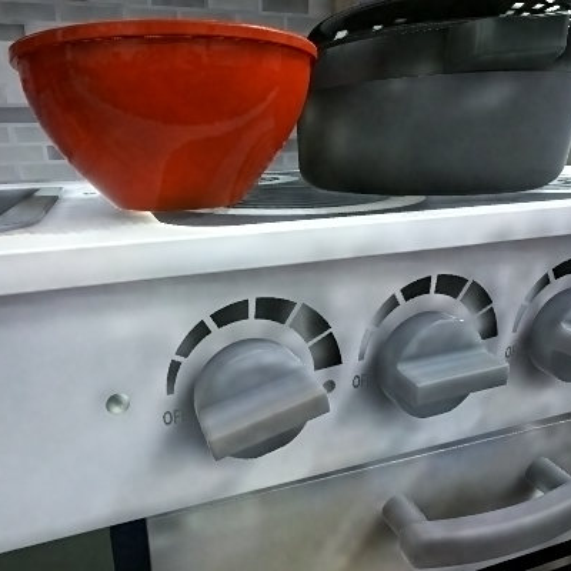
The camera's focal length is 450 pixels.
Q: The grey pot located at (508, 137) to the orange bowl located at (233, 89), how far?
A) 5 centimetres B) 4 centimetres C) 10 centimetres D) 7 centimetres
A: C)
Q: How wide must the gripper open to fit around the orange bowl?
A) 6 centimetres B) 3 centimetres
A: A)
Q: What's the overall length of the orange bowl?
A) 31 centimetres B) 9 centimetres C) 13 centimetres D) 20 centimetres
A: B)
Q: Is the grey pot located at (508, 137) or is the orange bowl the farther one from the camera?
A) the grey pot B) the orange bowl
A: A)
